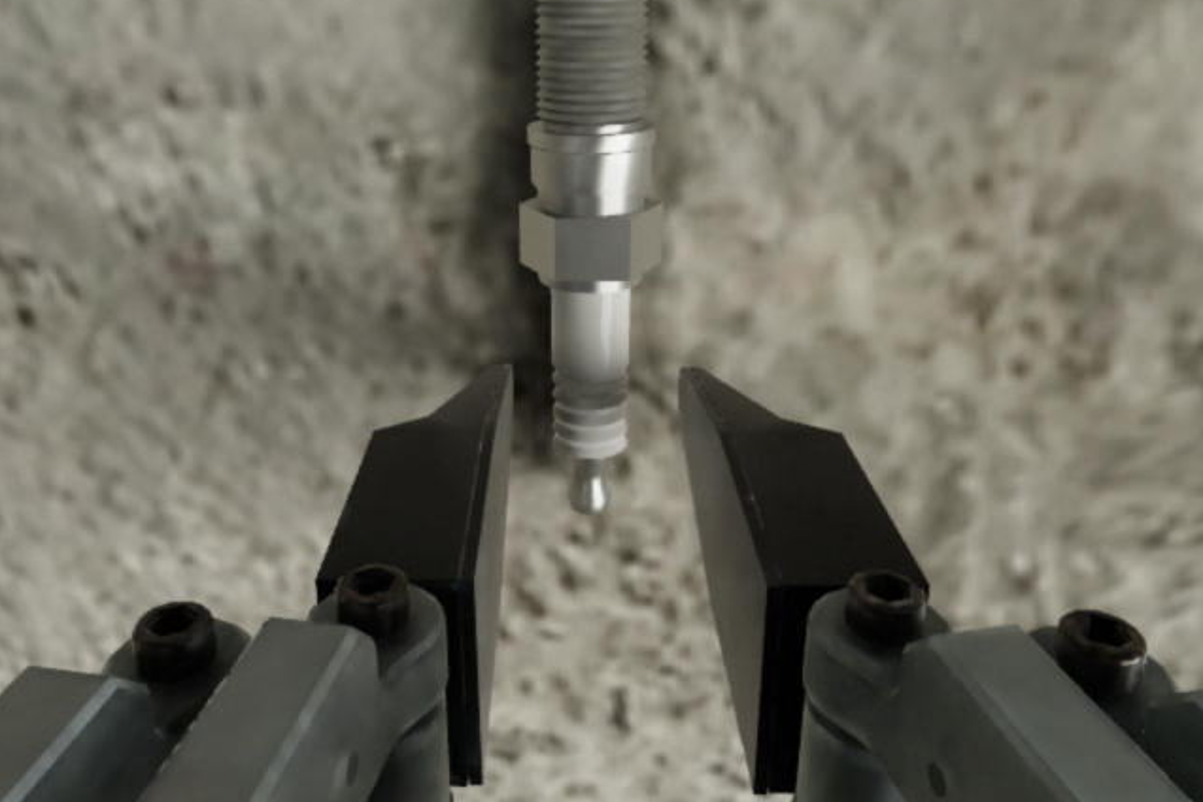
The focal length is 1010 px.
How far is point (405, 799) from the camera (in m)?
0.07
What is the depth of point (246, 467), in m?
0.15
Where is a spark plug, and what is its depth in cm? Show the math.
Pixel: (578, 163)
Opposite edges: (519, 227), (662, 227)
Apparent span = 662 - 519 = 143 px
Real span ~ 1.8 cm
Depth = focal length * real span / apparent span = 1010 * 1.8 / 143 = 12.7 cm
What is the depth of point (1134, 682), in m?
0.06
